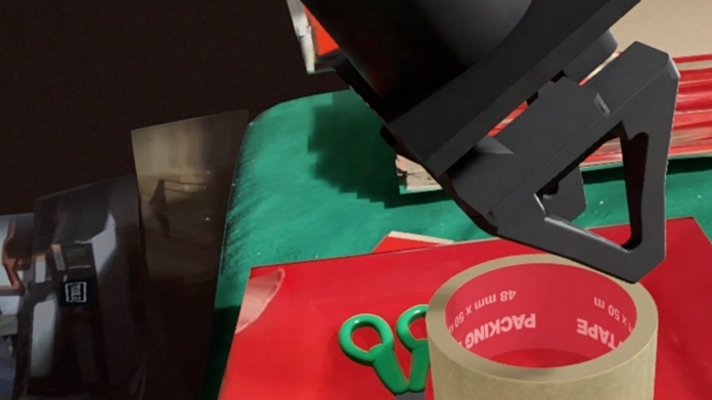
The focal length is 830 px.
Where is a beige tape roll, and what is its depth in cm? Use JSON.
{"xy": [475, 316], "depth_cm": 37.6}
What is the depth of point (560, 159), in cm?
22.3
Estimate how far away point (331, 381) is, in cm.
39.5
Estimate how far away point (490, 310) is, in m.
0.380
